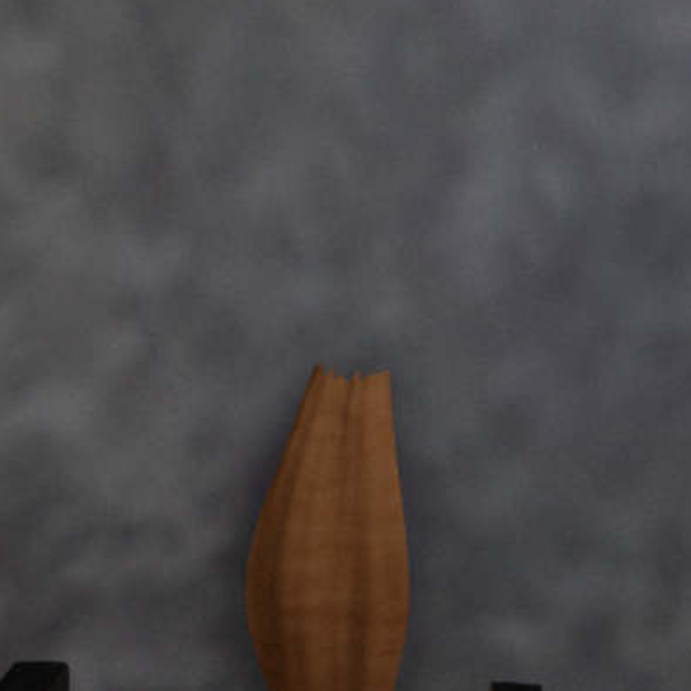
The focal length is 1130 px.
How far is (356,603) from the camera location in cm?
19.8

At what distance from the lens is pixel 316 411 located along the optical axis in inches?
7.87

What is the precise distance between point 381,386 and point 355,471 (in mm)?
16

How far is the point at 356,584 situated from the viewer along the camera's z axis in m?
0.197

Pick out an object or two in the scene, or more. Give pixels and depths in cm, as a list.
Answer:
- tan husk (319,534): 19.6 cm

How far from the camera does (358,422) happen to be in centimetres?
19.9

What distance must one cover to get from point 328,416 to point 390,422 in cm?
1.1

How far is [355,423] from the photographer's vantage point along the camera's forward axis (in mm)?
200

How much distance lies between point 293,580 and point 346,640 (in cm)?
1.5

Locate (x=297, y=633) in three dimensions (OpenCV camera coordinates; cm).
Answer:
(-0.8, 5.1, 19.7)

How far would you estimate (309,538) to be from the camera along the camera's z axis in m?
0.196

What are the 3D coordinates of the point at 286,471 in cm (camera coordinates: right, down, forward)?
(-1.0, 2.2, 19.9)

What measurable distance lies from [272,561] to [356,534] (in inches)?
0.61

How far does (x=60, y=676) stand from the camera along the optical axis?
150 mm

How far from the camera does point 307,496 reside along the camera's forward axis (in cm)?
19.7
